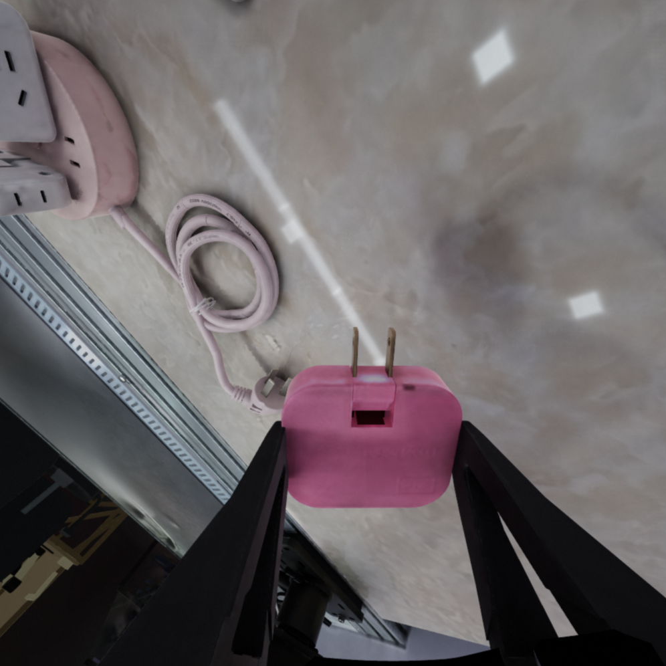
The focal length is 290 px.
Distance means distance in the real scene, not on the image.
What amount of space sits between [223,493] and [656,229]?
0.522m

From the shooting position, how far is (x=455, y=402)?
0.330 ft

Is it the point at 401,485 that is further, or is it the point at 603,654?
the point at 401,485

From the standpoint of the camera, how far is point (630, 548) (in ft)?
0.692

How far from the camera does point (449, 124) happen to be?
130 millimetres

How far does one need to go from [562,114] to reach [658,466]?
0.670ft

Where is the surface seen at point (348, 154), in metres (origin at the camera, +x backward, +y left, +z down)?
(-0.151, -0.008, -0.092)

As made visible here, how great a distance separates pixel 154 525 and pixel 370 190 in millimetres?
879

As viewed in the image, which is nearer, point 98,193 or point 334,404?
point 334,404

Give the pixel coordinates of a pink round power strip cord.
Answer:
[235, 233]

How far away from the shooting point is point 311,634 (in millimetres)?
375

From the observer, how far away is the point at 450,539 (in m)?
0.287

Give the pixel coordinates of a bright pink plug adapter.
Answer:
[360, 433]

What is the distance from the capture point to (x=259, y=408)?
233 millimetres

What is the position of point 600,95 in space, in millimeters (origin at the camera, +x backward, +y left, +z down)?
(-110, -101, -89)

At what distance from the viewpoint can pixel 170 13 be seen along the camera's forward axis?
0.148 meters

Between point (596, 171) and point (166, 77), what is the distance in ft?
0.725

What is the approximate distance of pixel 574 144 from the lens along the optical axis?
0.119 m

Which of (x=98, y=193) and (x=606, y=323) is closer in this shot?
(x=606, y=323)
